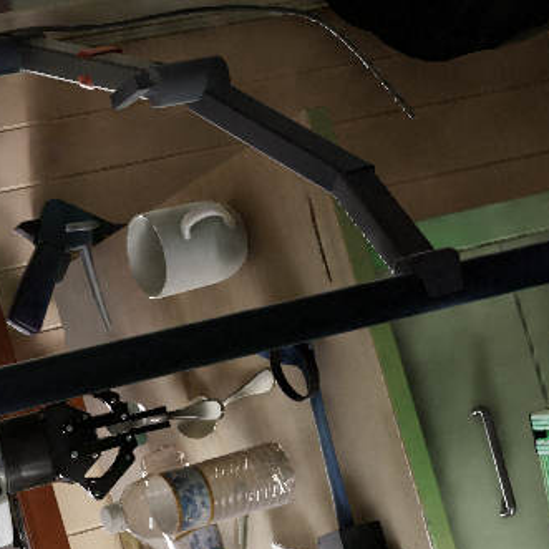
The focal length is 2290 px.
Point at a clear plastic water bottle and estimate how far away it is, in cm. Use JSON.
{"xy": [150, 511], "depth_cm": 218.7}
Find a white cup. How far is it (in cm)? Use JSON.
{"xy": [193, 249], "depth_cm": 218.6}
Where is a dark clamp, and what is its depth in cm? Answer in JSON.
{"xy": [52, 234], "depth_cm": 252.7}
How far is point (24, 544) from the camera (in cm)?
229.4
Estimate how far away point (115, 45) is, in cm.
280.7
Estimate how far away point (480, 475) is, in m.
2.139
